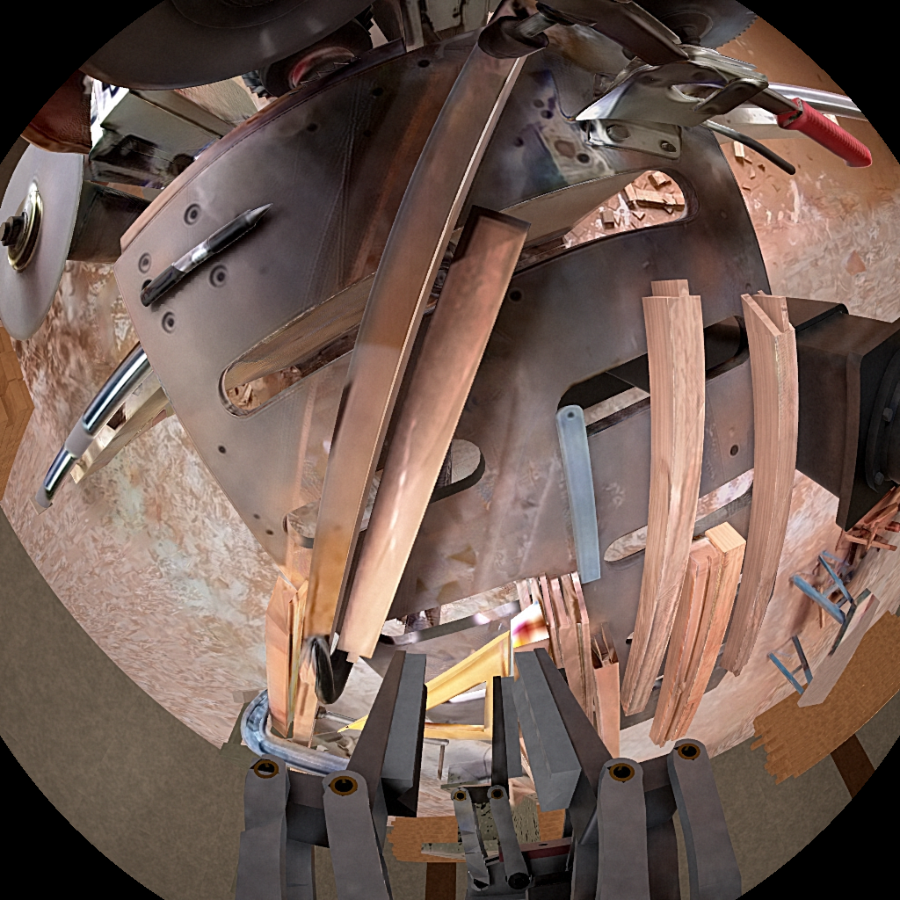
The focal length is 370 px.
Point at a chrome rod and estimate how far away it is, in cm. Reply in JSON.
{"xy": [119, 379], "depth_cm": 32.1}
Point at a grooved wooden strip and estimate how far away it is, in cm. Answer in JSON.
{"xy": [701, 572], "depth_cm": 27.0}
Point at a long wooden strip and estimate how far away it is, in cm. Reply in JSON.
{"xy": [764, 546], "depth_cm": 26.6}
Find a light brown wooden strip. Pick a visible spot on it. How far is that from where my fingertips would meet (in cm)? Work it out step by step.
Where the fingertips would meet: at (470, 673), depth ≈ 12.2 cm
Light brown wooden strip: at (472, 281), depth ≈ 19.7 cm
Ahead = object depth - fingertip depth = 19.7 - 12.2 = 7.5 cm
Right of the fingertips ≈ 0.5 cm
Down from the fingertips ≈ -18.2 cm
Distance = sqrt(ahead^2 + right^2 + down^2) = sqrt(7.5^2 + 0.5^2 + (-18.2)^2) = 19.7 cm
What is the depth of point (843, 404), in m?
0.173
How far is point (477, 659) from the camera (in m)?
0.189
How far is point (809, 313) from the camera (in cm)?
23.3
